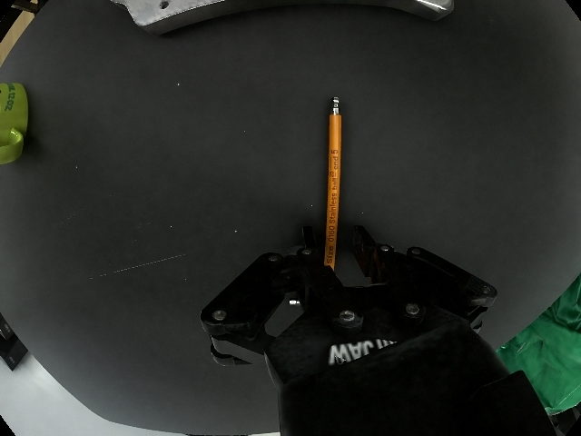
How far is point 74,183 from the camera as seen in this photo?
155 mm

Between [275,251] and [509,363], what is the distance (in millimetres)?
662

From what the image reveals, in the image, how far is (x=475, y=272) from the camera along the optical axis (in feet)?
0.652

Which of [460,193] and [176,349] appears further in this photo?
[176,349]

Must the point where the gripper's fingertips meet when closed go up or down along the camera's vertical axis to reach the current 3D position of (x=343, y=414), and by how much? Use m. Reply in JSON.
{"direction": "down", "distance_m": 0.024}

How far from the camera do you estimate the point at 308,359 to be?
68 mm

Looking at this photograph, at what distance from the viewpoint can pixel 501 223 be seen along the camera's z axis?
0.181 metres

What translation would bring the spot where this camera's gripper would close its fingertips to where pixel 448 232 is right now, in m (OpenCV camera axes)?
(0.108, -0.003, 0.003)

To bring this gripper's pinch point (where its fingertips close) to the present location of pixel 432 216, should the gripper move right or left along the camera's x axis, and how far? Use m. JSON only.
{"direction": "right", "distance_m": 0.086}

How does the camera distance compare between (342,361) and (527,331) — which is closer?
(342,361)

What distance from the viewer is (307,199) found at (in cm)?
16.8

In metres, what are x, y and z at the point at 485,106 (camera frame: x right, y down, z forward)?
(0.166, -0.095, 0.143)

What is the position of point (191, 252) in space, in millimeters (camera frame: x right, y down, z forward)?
(-79, 28, 180)

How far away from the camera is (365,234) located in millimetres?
157

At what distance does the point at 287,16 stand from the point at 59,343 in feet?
1.785

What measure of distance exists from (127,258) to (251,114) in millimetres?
162

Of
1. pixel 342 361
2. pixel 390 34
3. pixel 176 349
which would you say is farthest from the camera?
pixel 176 349

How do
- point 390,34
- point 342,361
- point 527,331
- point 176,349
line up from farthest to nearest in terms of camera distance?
1. point 527,331
2. point 176,349
3. point 390,34
4. point 342,361

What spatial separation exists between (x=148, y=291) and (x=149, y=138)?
0.137 metres

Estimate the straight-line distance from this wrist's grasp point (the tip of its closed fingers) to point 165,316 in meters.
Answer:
0.177

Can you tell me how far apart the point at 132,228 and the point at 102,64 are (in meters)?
0.141

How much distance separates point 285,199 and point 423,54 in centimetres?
15.3

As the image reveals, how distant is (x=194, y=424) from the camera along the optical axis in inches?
11.95

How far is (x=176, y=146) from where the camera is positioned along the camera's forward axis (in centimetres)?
15.2

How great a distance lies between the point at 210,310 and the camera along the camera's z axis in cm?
8.6

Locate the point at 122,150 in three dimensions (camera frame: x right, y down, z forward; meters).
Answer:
(-0.129, -0.052, 0.150)
